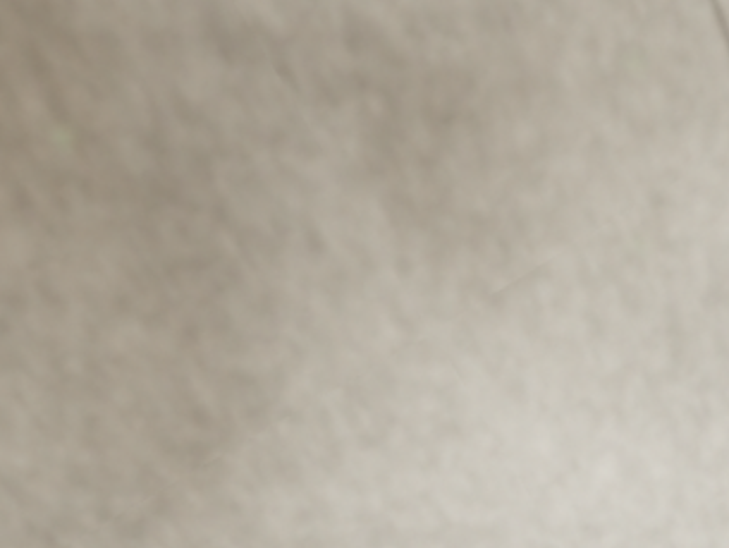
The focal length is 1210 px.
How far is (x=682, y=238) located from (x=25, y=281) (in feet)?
0.27

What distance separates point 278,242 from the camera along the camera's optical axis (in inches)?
5.69

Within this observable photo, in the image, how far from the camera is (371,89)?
14.0 cm

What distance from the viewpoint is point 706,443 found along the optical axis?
0.17 m

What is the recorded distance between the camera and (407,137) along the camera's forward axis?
0.14 metres

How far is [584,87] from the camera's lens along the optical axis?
0.15m

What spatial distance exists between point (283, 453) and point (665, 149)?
6.2cm

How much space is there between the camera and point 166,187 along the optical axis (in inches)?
5.47

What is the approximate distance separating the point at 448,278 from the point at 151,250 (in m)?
0.04

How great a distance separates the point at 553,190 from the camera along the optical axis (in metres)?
0.15

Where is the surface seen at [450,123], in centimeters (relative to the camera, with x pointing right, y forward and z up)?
(1.0, 14.4, 1.8)

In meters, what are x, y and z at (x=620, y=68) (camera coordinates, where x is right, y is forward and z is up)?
(0.031, 0.147, 0.025)

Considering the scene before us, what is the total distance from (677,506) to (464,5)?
3.18 inches

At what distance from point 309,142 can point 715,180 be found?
54mm

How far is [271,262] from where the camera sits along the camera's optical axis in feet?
0.48

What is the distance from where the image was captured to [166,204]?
5.50 inches

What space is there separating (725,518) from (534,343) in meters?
0.05

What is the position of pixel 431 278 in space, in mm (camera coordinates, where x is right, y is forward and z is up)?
(8, 151, -1)
